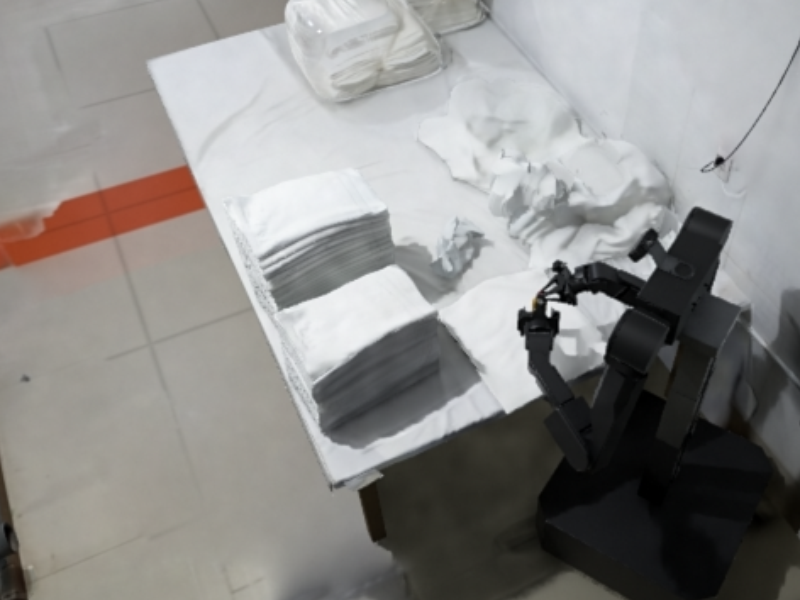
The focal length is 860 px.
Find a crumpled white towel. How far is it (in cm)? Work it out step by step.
Pixel: (531, 185)
Edges: (490, 173), (551, 208)
Apparent size = sqrt((551 - 490)**2 + (208 - 173)**2) = 70 px
True size ~ 22.0 cm
Depth = focal length * true size / apparent size = 860 * 22.0 / 70 = 270.3 cm
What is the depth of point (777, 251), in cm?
245.8
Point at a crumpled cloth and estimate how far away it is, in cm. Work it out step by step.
Pixel: (461, 246)
Edges: (440, 274), (469, 220)
Apparent size = sqrt((469 - 440)**2 + (274 - 220)**2) = 61 px
True size ~ 19.3 cm
Depth = focal length * true size / apparent size = 860 * 19.3 / 61 = 272.1 cm
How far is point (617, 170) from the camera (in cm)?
281.7
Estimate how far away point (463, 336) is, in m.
2.52
